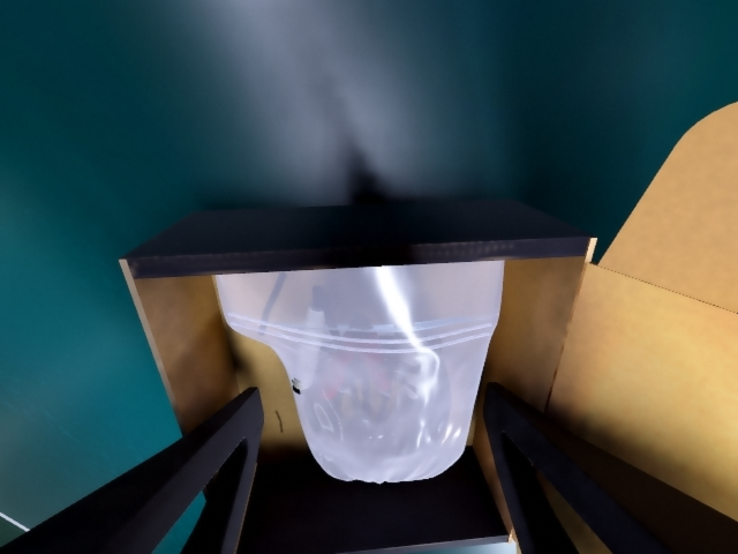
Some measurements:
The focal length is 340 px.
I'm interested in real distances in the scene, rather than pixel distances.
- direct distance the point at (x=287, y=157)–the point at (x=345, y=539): 12.3cm
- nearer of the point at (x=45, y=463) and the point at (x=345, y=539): The point at (x=345, y=539)
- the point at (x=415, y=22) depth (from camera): 8.8cm
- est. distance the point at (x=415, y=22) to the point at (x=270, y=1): 3.7cm
